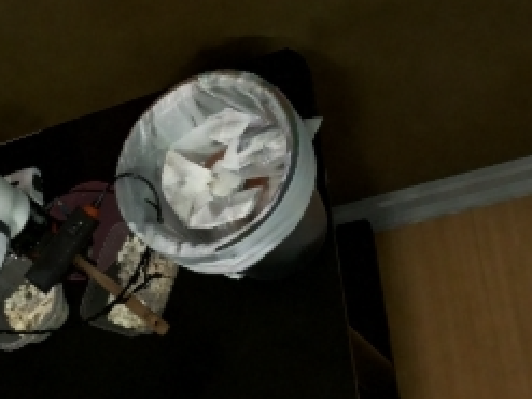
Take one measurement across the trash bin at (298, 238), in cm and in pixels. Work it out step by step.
Physical size ≈ 29.4 cm
Edges: (221, 71), (221, 273)
Size in the image = 273 − 71 = 202 px
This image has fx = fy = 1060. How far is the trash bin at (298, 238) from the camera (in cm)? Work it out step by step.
Depth = focal length × physical size ÷ size in the image = 1060 × 29.4 ÷ 202 = 154.3 cm
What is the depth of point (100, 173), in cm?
193.9
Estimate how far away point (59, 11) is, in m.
1.707
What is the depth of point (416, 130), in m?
2.109
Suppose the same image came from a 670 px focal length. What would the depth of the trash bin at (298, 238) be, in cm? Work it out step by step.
Depth = focal length × physical size ÷ size in the image = 670 × 29.4 ÷ 202 = 97.5 cm
